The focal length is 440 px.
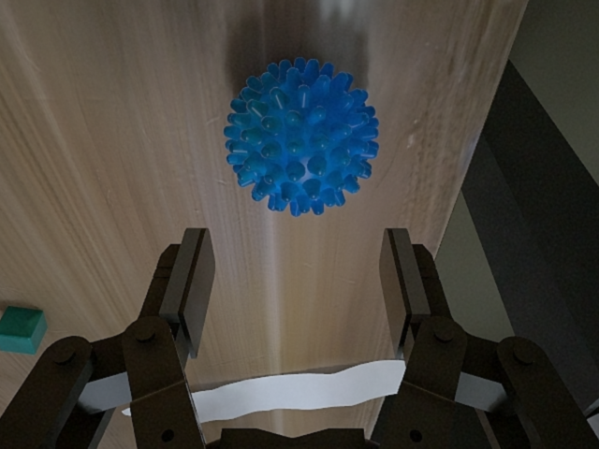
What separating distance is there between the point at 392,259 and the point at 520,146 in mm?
723

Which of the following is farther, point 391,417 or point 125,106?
point 125,106

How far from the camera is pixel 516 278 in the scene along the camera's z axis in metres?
0.654

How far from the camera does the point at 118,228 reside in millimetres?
284

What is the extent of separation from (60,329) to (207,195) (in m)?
0.211

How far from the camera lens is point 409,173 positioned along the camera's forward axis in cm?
24.9

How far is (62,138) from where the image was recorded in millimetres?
235

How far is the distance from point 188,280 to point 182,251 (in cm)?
1.2

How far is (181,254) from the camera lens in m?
0.135

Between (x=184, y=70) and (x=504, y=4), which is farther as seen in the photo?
(x=184, y=70)

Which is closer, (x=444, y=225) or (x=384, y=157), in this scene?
(x=384, y=157)

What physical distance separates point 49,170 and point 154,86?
0.290 ft

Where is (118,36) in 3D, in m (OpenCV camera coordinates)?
(-0.080, -0.083, 0.195)

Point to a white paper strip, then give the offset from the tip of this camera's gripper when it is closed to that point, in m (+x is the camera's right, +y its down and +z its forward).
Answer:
[288, 393], offset (-0.010, 0.165, 0.303)

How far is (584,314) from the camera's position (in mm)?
519

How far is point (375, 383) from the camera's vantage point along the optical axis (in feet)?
1.445

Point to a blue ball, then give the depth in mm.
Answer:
(300, 161), 171 mm

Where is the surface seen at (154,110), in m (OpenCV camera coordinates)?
(-0.072, -0.057, 0.222)

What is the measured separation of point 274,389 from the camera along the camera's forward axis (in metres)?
0.450
